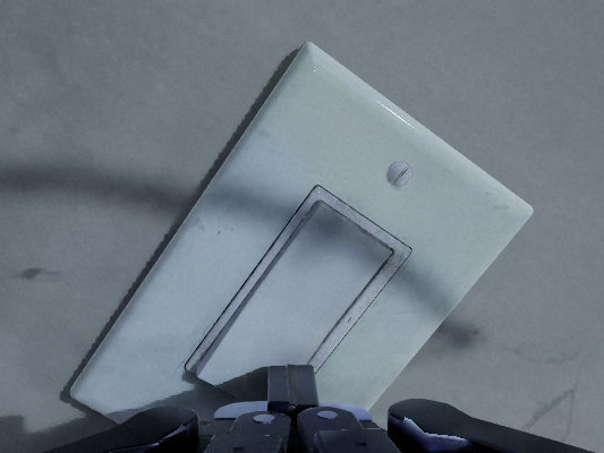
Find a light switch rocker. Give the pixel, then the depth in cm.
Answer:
(335, 271), 16.2 cm

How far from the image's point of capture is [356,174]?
15.6cm

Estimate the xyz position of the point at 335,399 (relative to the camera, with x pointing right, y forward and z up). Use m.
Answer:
(0.010, 0.175, -0.052)

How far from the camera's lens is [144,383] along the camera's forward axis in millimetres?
169

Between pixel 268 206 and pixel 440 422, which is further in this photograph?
pixel 268 206

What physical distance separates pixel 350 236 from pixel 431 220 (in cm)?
2.3

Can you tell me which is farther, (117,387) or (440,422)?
(117,387)

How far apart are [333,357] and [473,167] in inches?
2.64

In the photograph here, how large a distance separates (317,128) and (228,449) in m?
0.086

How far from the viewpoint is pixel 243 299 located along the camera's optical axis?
16.3 cm

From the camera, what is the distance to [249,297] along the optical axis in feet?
0.528

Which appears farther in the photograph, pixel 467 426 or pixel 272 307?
pixel 272 307

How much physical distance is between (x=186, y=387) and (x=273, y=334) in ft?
0.104

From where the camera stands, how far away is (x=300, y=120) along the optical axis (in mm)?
150

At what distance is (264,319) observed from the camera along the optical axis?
163 mm

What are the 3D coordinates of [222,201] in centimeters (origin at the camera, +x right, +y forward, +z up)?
(-2.1, 15.5, 0.7)

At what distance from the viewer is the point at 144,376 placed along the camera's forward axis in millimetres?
168

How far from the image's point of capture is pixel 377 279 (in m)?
0.164
